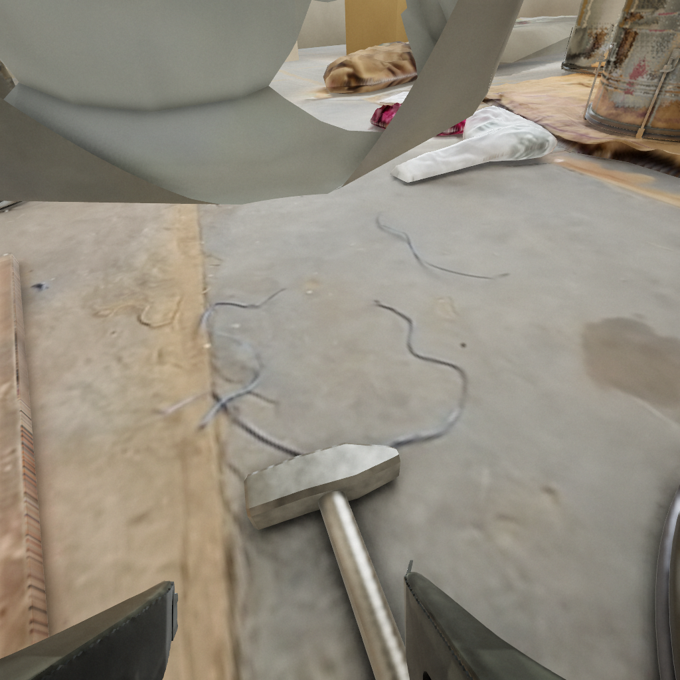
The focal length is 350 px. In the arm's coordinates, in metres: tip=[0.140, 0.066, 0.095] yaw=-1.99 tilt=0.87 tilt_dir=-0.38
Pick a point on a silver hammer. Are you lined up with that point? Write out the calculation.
Silver hammer: at (349, 473)
Where the gripper would land if lowered straight down: (326, 663)
Error right in the image ≈ 0.013 m
Error up in the image ≈ 0.074 m
Image right, in the arm's axes = (cos(yaw), sin(yaw)) = (cos(-1.99), sin(-1.99)) = (-0.407, -0.913)
Image up, in the arm's axes = (-sin(yaw), cos(yaw)) = (0.913, -0.407)
Move = error right × image right + error up × image up = 0.013 × (-0.407, -0.913) + 0.074 × (0.913, -0.407) = (0.062, -0.042) m
Goal = tip + move = (0.140, 0.066) + (0.062, -0.042) = (0.202, 0.024) m
Distance to move = √(0.062² + (-0.042)²) = 0.075 m
Lined up (within 0.02 m)? 0.075 ≥ 0.02, so no
